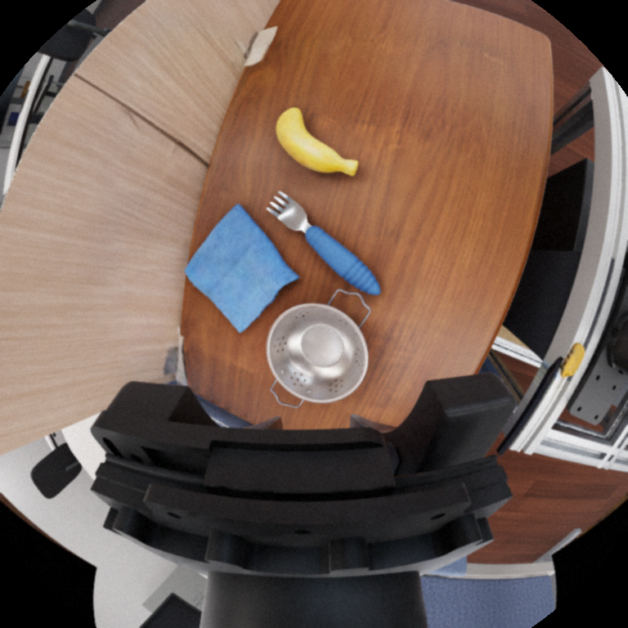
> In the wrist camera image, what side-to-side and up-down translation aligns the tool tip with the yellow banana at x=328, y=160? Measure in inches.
Right: 0.5 inches, then up: 6.2 inches
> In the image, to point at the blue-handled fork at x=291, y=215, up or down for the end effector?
Up
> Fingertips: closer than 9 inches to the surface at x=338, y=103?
No
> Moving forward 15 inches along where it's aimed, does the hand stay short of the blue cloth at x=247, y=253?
No
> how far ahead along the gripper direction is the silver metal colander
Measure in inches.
About 4.3 inches
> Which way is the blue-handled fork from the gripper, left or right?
Left
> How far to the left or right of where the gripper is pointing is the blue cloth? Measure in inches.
Left: 2.9 inches
